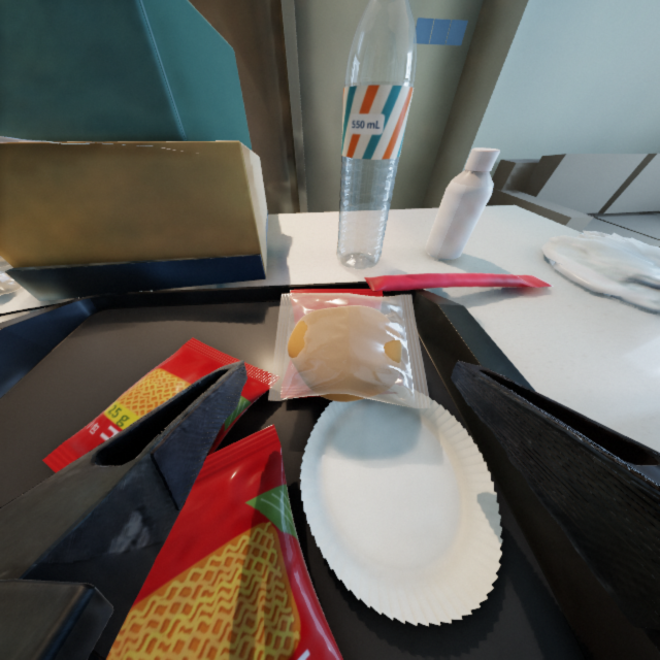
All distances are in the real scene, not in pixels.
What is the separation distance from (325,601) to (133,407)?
0.479ft

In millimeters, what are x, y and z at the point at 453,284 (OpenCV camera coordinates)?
(140, -52, 227)

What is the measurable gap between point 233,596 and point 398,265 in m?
0.335

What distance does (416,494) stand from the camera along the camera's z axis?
11.8 centimetres

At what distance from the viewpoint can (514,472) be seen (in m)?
0.117

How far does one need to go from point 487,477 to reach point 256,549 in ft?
0.400

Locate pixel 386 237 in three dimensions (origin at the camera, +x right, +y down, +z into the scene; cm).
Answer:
(10.5, -17.3, 37.5)

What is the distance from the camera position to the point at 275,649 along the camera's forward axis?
0.070 m

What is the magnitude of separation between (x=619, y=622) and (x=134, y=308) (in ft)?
1.289

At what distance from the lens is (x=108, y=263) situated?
9.09 inches

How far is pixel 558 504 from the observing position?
49mm

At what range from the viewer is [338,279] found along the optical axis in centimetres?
27.8

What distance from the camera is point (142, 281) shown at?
24.7 cm

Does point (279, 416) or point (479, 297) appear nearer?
point (279, 416)

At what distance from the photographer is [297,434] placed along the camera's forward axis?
140 mm

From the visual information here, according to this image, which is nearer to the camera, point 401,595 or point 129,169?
point 401,595

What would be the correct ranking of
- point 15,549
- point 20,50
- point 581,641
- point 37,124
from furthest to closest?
point 37,124 → point 20,50 → point 581,641 → point 15,549
